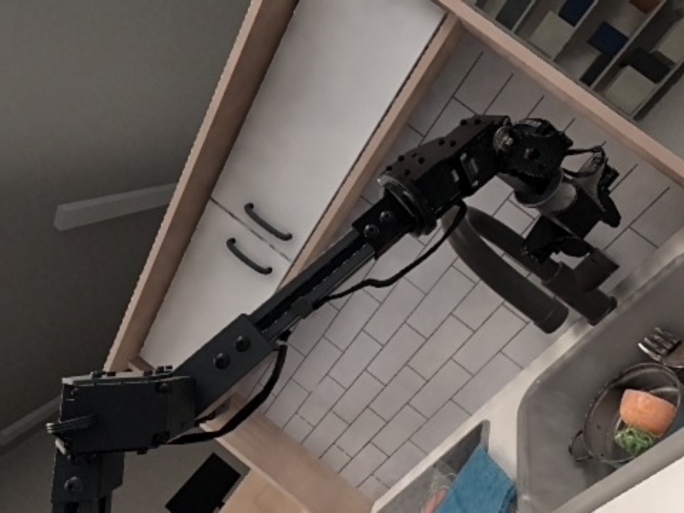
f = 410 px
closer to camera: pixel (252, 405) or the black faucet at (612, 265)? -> Pixel (252, 405) sits closer.
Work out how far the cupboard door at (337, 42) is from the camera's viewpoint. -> Estimated at 15.2 inches.
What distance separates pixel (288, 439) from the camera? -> Pixel (288, 439) sits about 25.8 inches away.
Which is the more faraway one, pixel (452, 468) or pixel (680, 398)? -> The farther one is pixel (452, 468).
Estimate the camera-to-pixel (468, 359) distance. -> 19.7 inches from the camera.
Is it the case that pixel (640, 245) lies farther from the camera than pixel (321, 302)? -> yes
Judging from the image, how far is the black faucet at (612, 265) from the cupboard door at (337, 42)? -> roughly 13.2 inches
